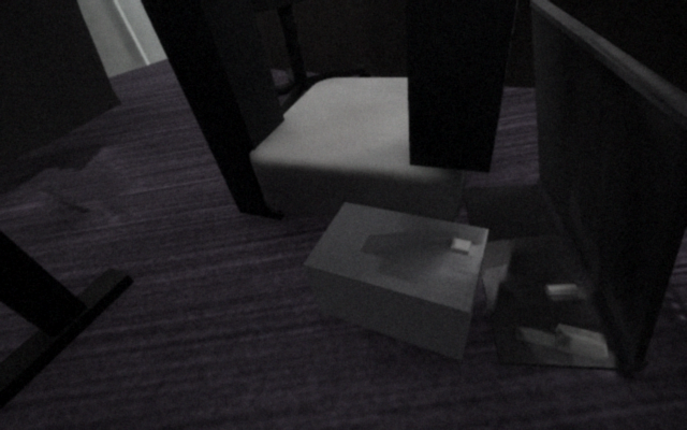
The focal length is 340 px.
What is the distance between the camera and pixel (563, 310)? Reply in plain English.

Relative to the camera, pixel (563, 310) sits at a depth of 61.2 cm.

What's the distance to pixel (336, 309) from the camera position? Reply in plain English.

From the viewpoint of this photo, pixel (336, 309) is 65.7 cm away.

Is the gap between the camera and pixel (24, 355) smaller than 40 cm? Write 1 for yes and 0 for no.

0

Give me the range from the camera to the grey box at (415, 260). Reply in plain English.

Relative to the camera, the grey box at (415, 260) sits at a depth of 56.8 cm.

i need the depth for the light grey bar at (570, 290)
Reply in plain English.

The scene depth at the light grey bar at (570, 290) is 62.1 cm.

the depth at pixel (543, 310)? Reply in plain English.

From the viewpoint of this photo, pixel (543, 310) is 61.8 cm away.

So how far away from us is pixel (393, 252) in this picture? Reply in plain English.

Pixel (393, 252) is at a depth of 58.9 cm.

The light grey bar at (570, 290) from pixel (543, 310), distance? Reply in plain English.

Between the light grey bar at (570, 290) and pixel (543, 310), the distance is 6.1 cm.

